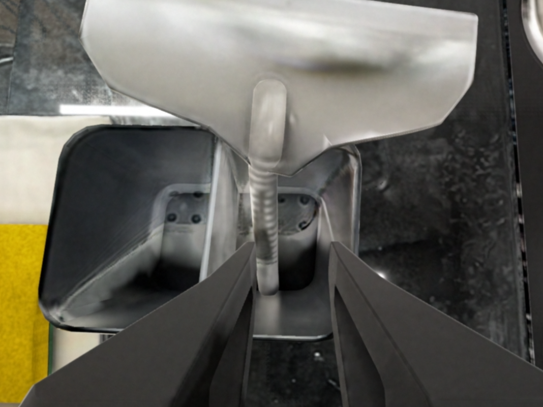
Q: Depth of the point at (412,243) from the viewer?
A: I'd estimate 25.4 cm.
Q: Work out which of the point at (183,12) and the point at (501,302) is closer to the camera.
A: The point at (183,12), by the look of it.
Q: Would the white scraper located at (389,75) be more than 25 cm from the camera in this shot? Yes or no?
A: no
